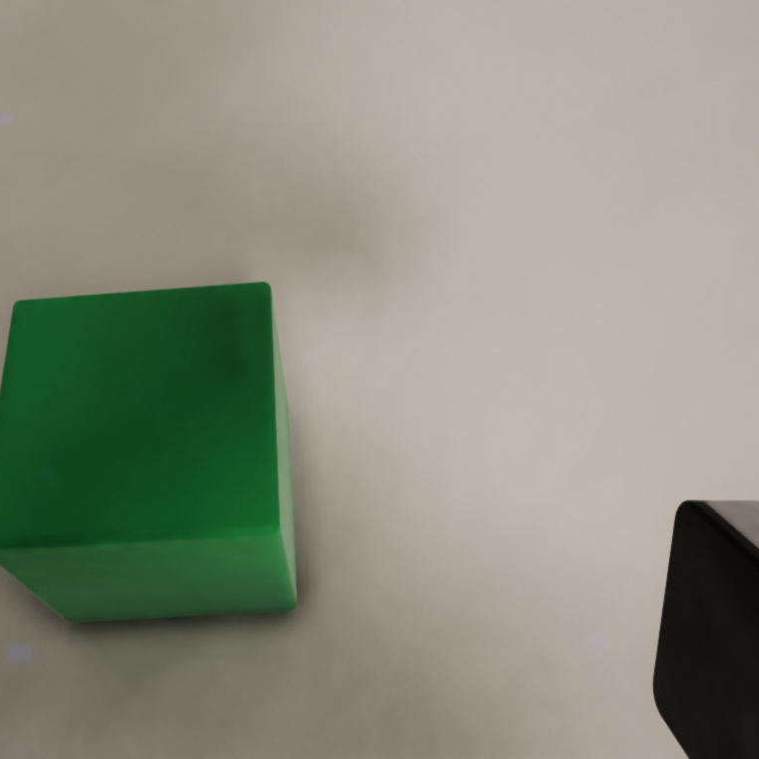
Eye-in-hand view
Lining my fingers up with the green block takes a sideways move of 1 inch left.
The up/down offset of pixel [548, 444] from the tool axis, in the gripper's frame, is 1 inch down.
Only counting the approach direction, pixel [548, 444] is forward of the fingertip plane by 4 inches.
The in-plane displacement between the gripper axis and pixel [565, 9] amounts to 4 inches right and 3 inches up.
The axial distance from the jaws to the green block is 2 inches.
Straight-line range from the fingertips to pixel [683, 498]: 5 inches.
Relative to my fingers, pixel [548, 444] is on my right.
